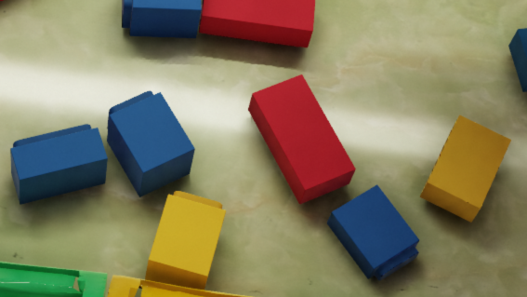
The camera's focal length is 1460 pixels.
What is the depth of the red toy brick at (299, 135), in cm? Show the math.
True size ≈ 6.7 cm
Edges: (272, 85), (330, 191)
Size in pixels = √((330 − 272)² + (191 − 85)²) = 121 px
Depth = focal length × true size ÷ size in pixels = 1460 × 6.7 ÷ 121 = 80.8 cm
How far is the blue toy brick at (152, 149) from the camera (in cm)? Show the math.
True size ≈ 5.2 cm
Edges: (125, 101), (172, 182)
Size in pixels = √((172 − 125)² + (182 − 101)²) = 94 px
Depth = focal length × true size ÷ size in pixels = 1460 × 5.2 ÷ 94 = 80.8 cm
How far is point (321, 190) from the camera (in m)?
0.796
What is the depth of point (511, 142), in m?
0.839
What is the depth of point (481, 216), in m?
0.814
